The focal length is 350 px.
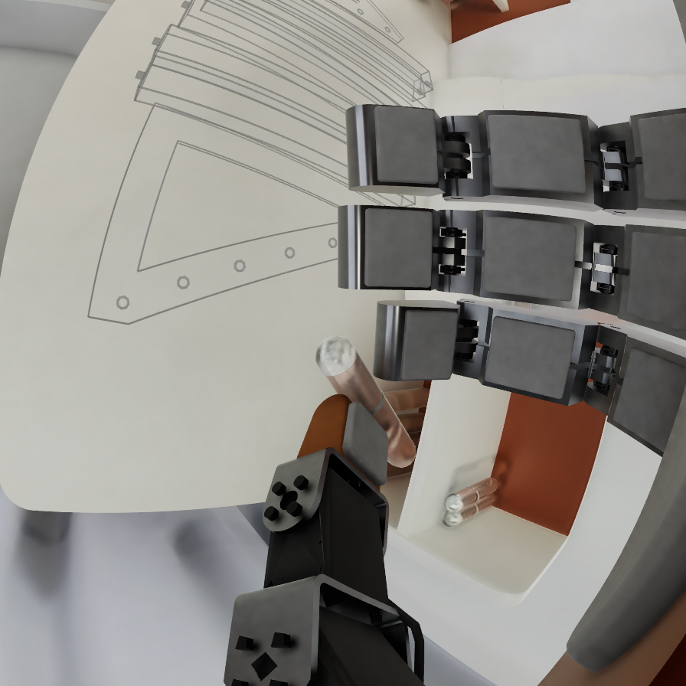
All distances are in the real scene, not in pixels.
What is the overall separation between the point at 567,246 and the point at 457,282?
44mm

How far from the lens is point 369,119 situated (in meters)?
0.10

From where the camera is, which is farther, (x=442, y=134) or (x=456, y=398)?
(x=456, y=398)

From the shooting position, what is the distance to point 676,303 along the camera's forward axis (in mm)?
66

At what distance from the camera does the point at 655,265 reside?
0.235ft

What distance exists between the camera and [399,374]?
0.13 meters

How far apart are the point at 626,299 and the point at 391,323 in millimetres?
85

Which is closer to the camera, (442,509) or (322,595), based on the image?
(322,595)

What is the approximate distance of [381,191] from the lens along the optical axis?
0.382 feet

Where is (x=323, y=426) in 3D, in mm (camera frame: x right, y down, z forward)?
(-7, 28, 116)

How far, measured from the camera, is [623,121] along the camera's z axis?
0.609 ft

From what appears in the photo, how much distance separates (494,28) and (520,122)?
0.42 m

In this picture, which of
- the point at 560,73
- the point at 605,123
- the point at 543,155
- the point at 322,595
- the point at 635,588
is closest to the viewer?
the point at 635,588

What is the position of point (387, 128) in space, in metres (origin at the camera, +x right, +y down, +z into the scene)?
(0.015, -0.068, 0.095)

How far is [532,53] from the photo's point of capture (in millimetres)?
256

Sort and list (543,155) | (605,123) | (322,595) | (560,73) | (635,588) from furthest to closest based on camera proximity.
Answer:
(560,73) > (605,123) > (543,155) > (322,595) > (635,588)

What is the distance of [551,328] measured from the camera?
110 mm

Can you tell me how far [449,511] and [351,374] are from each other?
178 mm

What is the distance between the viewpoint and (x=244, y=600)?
6.1cm

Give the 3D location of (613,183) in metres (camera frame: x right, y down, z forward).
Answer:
(0.097, -0.057, 0.089)

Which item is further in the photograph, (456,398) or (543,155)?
(456,398)

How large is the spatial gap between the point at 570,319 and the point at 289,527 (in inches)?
4.73

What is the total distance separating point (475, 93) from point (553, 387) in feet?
1.12
